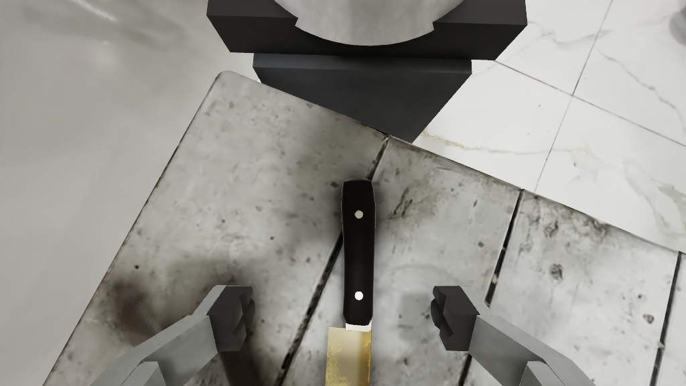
the kitchen knife located at <344, 372> z-depth (mm): 114
more distant of the spot at <104, 208> / the spot at <262, 351>: spot at <104, 208>
d(the spot at <662, 382>, the kitchen knife located at <344, 372>) (mm): 166
the spot at <662, 382> z-depth (mm): 119
Distance (the spot at <440, 246>, the spot at <45, 385>) (mm): 218
